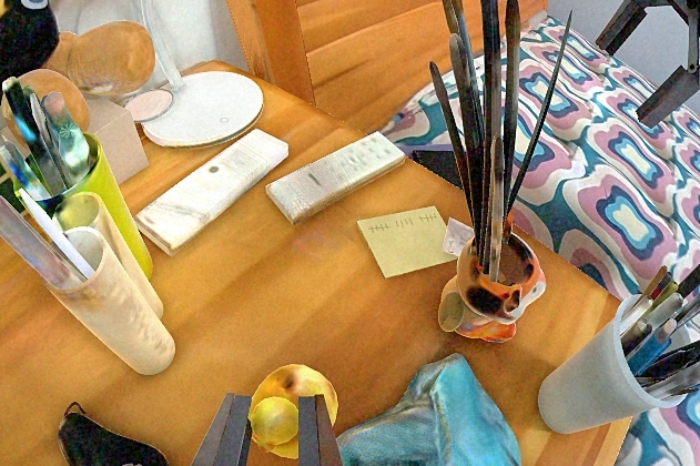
For alignment with the yellow paper slip, what lateral step should the arm take in inches?

Right by 4.1 inches.

whats the distance to the teddy bear at (17, 33) from the gripper fingers
Give it in inches.

14.2 inches.

In the wrist view, how should the gripper be shifted to sit in line with the white remote control at (306, 198) in inches?

Right by 0.7 inches, then up by 3.8 inches.

Does the TCP fall short of the white remote control at (306, 198) after 3 inches along its heading?

Yes.

Distance the end effector must still advance to draw level with the yellow paper slip in inches?

6.5 inches.

